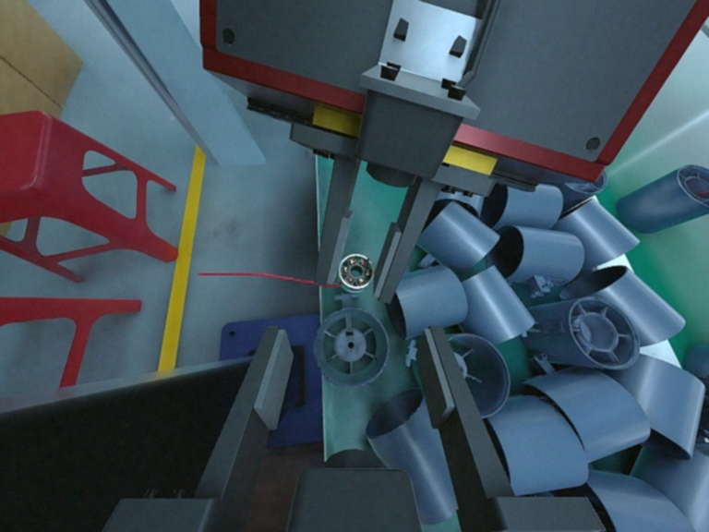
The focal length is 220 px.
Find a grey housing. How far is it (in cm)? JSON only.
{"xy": [344, 352], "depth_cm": 18.1}
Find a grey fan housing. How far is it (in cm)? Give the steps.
Position in the image: (555, 256)
Endpoints: (529, 296), (538, 229)
Span in pixels = √((538 - 529)² + (296 - 229)²) = 68 px
Actual span ≈ 6.1 cm
Depth = focal length · actual span / span in pixels = 220 · 6.1 / 68 = 19.7 cm
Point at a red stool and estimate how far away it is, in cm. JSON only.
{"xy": [31, 144], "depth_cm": 58.3}
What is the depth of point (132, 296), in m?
0.87
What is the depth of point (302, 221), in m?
1.01
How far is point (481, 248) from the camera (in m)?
0.18
